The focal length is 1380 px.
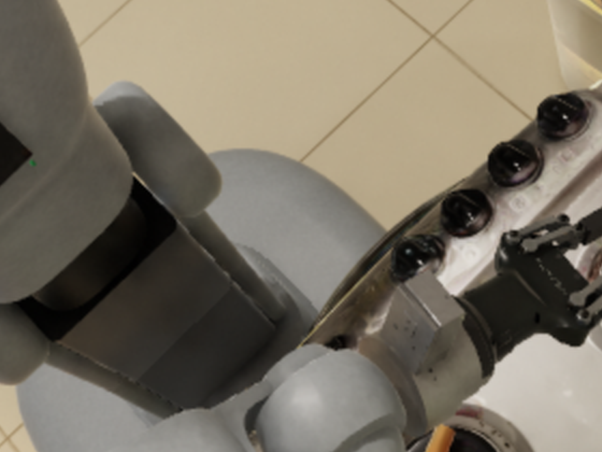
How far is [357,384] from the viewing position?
2.873 feet

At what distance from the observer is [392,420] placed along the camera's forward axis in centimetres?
88.3

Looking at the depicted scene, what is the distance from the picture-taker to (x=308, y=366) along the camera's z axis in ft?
2.90

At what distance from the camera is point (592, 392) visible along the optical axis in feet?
3.68

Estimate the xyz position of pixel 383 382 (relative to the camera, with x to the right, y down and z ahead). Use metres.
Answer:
(0.053, 0.099, 0.892)

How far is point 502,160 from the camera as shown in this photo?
1.19 meters

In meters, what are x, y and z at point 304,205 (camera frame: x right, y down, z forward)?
(0.005, -0.029, 1.917)

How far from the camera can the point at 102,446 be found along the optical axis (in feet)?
6.12

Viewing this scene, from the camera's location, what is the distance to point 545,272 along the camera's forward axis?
97.5 centimetres

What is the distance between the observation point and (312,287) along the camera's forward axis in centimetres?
186.3

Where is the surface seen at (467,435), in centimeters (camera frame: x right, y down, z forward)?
(13.2, 16.5, 110.5)

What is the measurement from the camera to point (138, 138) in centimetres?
120.1
